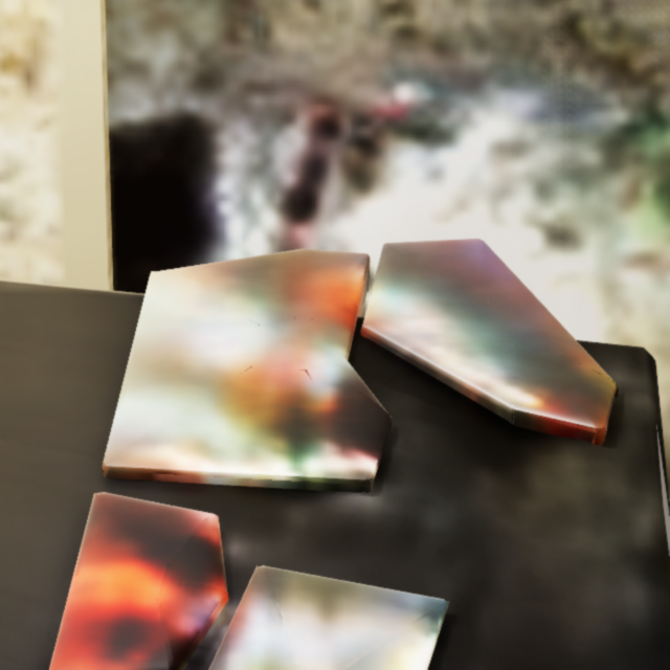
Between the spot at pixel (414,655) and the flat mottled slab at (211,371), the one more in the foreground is the spot at pixel (414,655).
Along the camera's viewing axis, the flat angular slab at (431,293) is 59cm out.
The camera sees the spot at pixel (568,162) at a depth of 75cm.
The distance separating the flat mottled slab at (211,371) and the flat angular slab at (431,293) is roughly 6cm.
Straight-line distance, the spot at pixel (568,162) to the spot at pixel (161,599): 31cm.
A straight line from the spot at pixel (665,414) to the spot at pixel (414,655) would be 34cm long.
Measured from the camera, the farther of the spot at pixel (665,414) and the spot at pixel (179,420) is the spot at pixel (665,414).
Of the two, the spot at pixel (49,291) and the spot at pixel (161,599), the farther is the spot at pixel (49,291).
